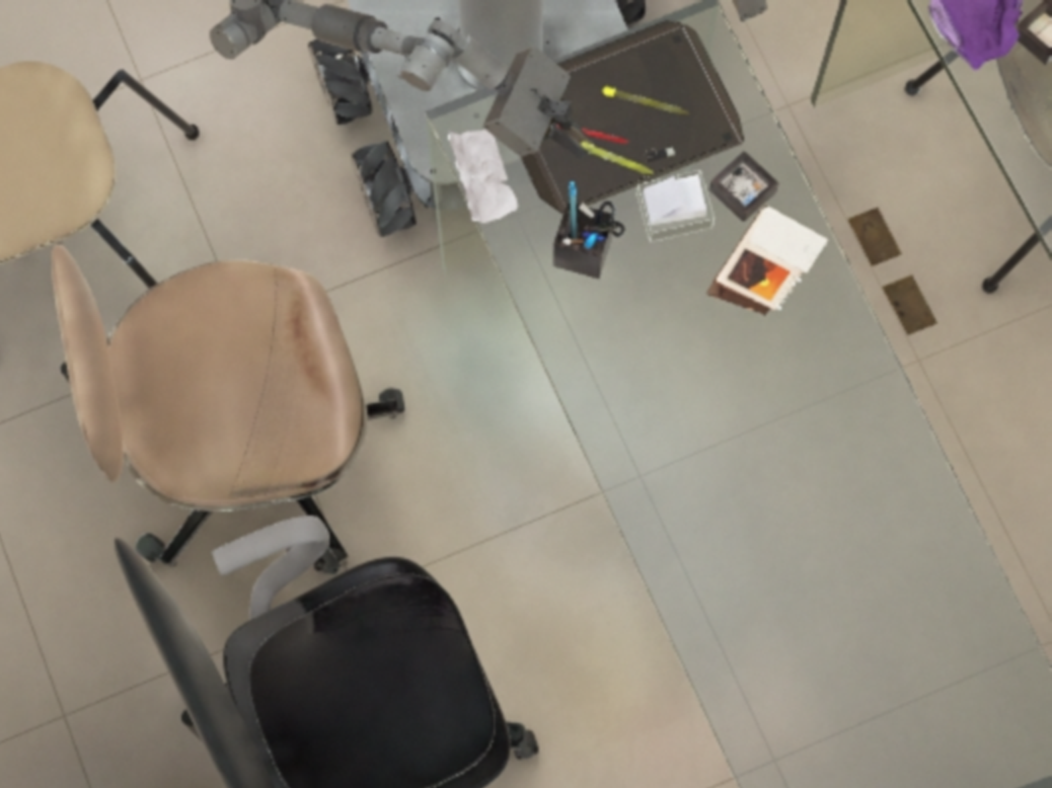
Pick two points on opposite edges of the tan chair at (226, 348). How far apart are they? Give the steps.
Actual size ~ 45.9 cm
Endpoints: (214, 511), (233, 258)
Size in the image = sqrt((233 - 214)**2 + (511 - 258)**2) = 254 px
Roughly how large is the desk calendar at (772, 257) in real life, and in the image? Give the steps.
Actual size ~ 16.5 cm
Endpoints: (740, 305), (797, 221)
Size in the image = sqrt((797 - 740)**2 + (305 - 221)**2) = 102 px
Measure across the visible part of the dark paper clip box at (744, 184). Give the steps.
Actual size ~ 8.5 cm
Endpoints: (724, 205), (761, 168)
Size in the image = sqrt((761 - 724)**2 + (205 - 168)**2) = 52 px
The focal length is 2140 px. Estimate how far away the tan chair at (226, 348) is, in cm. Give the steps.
Depth = focal length * actual size / size in the image = 2140 * 45.9 / 254 = 386.7 cm
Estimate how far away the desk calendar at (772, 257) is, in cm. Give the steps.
Depth = focal length * actual size / size in the image = 2140 * 16.5 / 102 = 346.2 cm
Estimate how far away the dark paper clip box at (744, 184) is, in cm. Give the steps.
Depth = focal length * actual size / size in the image = 2140 * 8.5 / 52 = 349.8 cm
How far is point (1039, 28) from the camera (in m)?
3.580
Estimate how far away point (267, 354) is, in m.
3.710
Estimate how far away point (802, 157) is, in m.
4.349
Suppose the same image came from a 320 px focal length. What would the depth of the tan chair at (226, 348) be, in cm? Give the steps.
Depth = focal length * actual size / size in the image = 320 * 45.9 / 254 = 57.8 cm
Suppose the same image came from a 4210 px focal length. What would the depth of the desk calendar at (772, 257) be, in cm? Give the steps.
Depth = focal length * actual size / size in the image = 4210 * 16.5 / 102 = 681.0 cm
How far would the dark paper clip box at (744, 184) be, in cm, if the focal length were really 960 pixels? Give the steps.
Depth = focal length * actual size / size in the image = 960 * 8.5 / 52 = 156.9 cm
